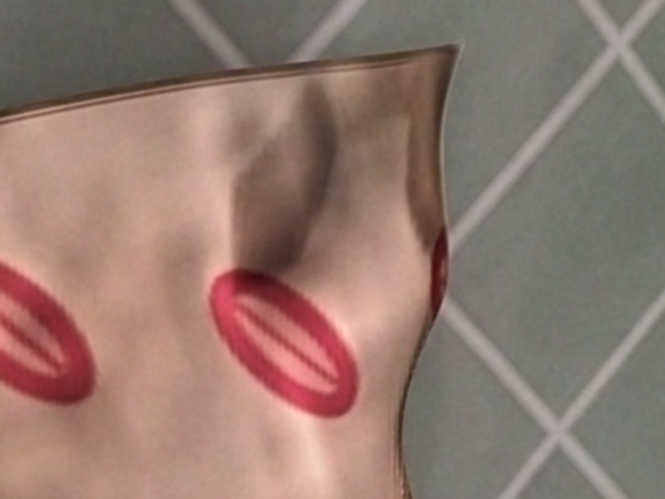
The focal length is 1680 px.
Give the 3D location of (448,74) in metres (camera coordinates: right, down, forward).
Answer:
(0.014, -0.021, 0.206)

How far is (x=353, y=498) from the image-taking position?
0.665ft

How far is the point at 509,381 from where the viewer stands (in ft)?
0.872

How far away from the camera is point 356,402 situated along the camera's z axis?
20.1 centimetres

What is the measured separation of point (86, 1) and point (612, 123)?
9.1 cm

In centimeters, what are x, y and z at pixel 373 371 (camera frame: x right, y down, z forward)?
(0.5, 1.5, 20.1)

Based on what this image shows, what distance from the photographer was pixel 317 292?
0.640 feet

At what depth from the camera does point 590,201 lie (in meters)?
0.268

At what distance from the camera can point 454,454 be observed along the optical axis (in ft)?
0.862

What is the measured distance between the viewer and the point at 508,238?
26.1 cm

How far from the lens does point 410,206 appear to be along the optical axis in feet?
0.659

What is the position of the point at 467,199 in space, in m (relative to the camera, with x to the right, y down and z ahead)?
(0.020, -0.007, 0.256)

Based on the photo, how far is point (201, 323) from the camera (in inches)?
7.48
